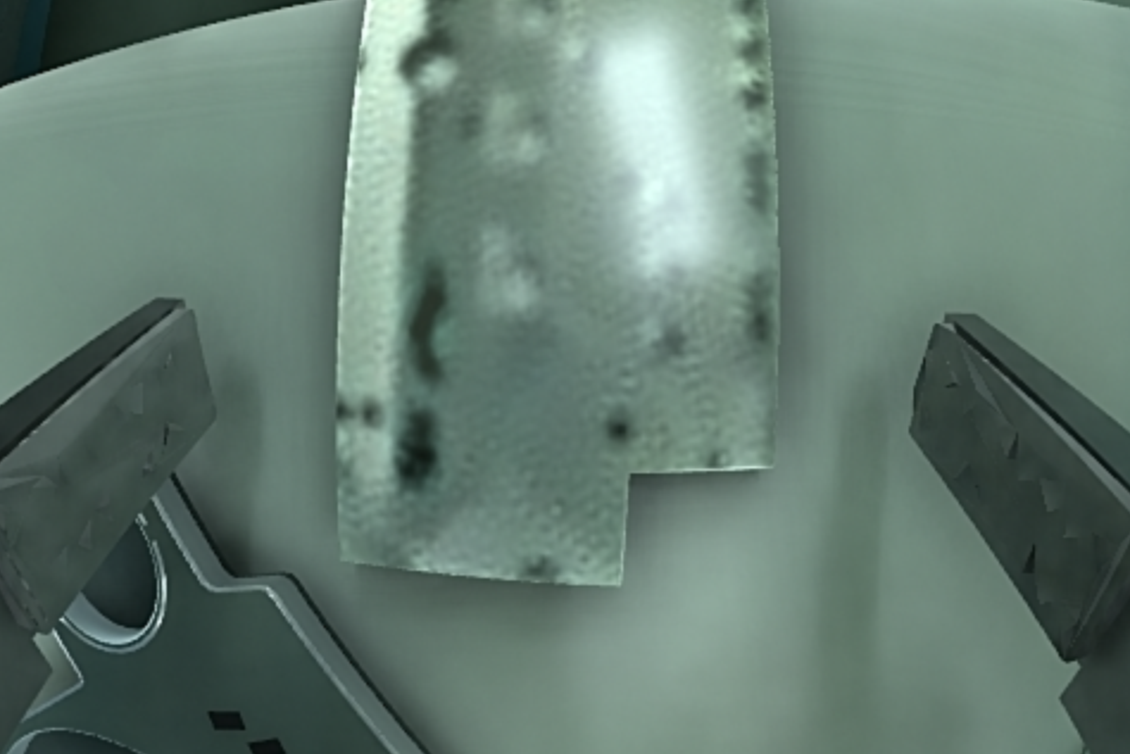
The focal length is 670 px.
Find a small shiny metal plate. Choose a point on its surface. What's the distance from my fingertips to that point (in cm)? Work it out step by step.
Where the fingertips would meet: at (559, 378), depth ≈ 7.3 cm
Small shiny metal plate: at (598, 239), depth ≈ 8.6 cm
Forward = object depth − fingertip depth = 8.6 − 7.3 = 1.3 cm
Right of the fingertips ≈ 0.5 cm
Down from the fingertips ≈ -1.6 cm
Straight-line distance = √(forward² + right² + down²) = √(1.3² + 0.5² + (-1.6)²) = 2.1 cm
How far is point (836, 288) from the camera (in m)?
0.09
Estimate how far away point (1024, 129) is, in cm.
9.6
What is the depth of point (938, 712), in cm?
8.6
